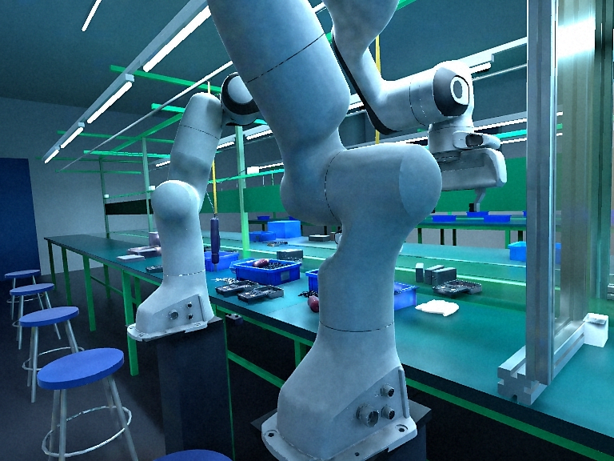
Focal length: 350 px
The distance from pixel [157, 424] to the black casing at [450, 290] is 1.59 m.
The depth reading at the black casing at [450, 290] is 1.10 m.
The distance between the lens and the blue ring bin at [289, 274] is 1.41 m.
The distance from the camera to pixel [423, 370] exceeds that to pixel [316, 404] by 0.22 m.
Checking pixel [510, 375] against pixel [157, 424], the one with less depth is pixel [510, 375].
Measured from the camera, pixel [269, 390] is 2.02 m away.
